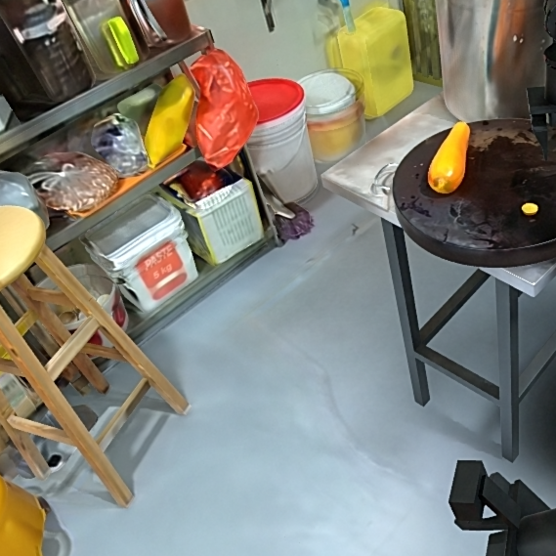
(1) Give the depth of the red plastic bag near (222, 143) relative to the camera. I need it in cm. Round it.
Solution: 180
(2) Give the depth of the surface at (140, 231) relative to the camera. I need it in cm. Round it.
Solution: 193
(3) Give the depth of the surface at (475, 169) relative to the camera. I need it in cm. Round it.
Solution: 107
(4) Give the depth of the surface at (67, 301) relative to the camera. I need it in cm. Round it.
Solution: 156
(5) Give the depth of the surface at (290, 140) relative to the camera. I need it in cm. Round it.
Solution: 221
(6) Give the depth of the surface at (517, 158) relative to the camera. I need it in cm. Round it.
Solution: 106
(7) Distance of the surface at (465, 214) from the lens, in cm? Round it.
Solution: 99
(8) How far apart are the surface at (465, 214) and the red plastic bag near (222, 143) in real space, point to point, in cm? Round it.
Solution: 96
